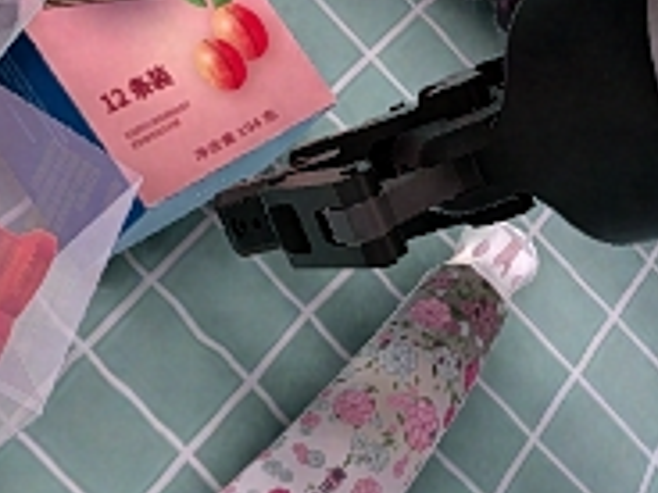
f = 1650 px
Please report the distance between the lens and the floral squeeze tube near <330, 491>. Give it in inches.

21.2

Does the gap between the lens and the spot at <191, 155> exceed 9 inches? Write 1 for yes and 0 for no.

1

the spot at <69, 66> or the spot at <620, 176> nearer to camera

spot at <620, 176>

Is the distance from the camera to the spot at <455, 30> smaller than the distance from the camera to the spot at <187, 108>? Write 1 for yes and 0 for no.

0

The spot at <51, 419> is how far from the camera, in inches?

20.1

